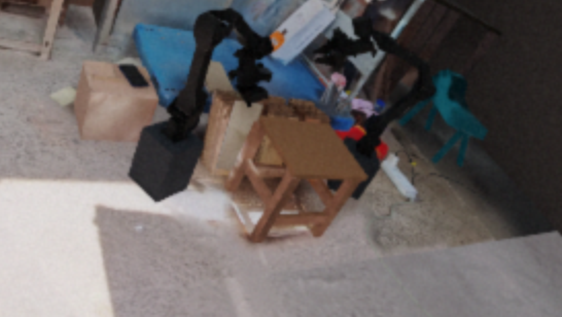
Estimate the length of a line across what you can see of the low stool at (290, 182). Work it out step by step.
Real size: about 38.3 cm
Opposite edges: (243, 145), (334, 217)
Apparent size = sqrt((334 - 243)^2 + (217 - 145)^2) = 116 px
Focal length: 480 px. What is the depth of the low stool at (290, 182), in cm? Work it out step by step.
Depth = focal length * real size / apparent size = 480 * 38.3 / 116 = 158.5 cm
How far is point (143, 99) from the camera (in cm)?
142.2
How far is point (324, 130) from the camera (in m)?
1.580
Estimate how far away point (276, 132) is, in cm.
141.2
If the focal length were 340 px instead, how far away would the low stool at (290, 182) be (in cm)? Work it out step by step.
Depth = focal length * real size / apparent size = 340 * 38.3 / 116 = 112.3 cm
